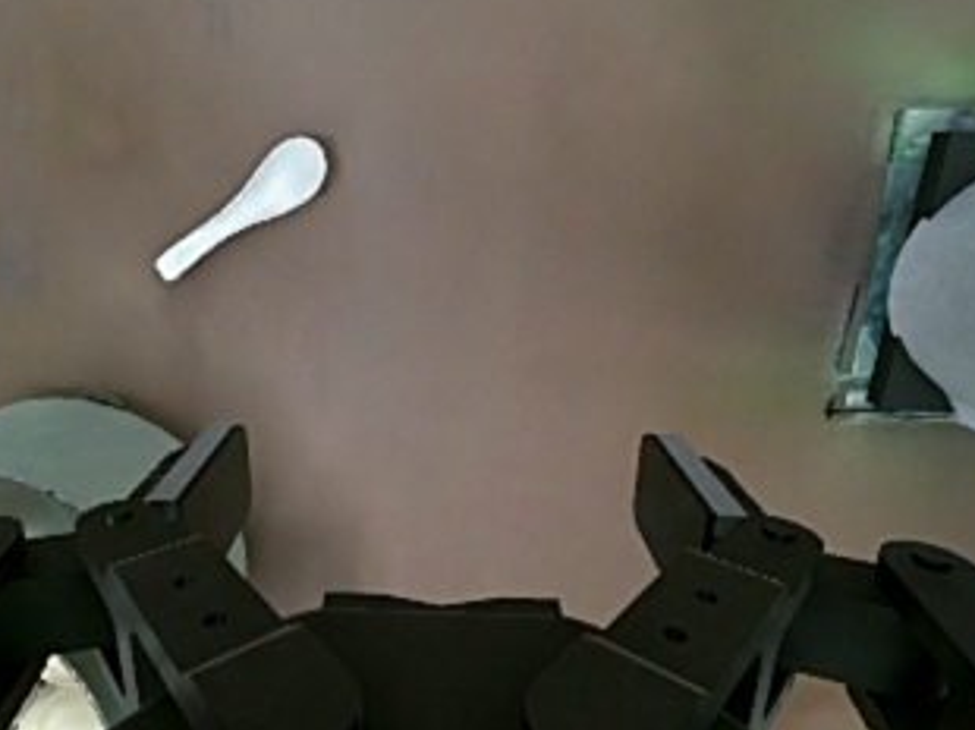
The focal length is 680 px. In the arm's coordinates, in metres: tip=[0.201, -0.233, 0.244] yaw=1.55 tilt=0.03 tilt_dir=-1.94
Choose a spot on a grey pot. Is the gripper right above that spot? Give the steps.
Grey pot: pixel (89, 451)
Spot straight below the gripper: (458, 263)
Gap right in the picture ≈ -0.224 m
Gap up in the picture ≈ -0.108 m
Picture right, in the arm's axes = (cos(yaw), sin(yaw)) = (cos(1.55), sin(1.55)) = (0.021, 1.000)
Picture up, in the arm's axes = (-sin(yaw), cos(yaw)) = (-1.000, 0.021)
Move = gap right × picture right + gap up × picture up = -0.224 × (0.021, 1.000) + (-0.108) × (-1.000, 0.021) = (0.103, -0.226) m
Goal = tip + move = (0.201, -0.233) + (0.103, -0.226) = (0.304, -0.459) m
Length of the move = √(0.103² + (-0.226)²) = 0.248 m
Lined up (within 0.02 m)? 0.248 ≥ 0.02, so no
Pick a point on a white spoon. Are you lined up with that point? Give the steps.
White spoon: pixel (287, 171)
Spot straight below the gripper: (458, 263)
Gap right in the picture ≈ -0.112 m
Gap up in the picture ≈ 0.059 m
Picture right, in the arm's axes = (cos(yaw), sin(yaw)) = (cos(1.55), sin(1.55)) = (0.021, 1.000)
Picture up, in the arm's axes = (-sin(yaw), cos(yaw)) = (-1.000, 0.021)
Move = gap right × picture right + gap up × picture up = -0.112 × (0.021, 1.000) + 0.059 × (-1.000, 0.021) = (-0.061, -0.111) m
Goal = tip + move = (0.201, -0.233) + (-0.061, -0.111) = (0.140, -0.344) m
Length of the move = √((-0.061)² + (-0.111)²) = 0.127 m
Lined up (within 0.02 m)? 0.127 ≥ 0.02, so no
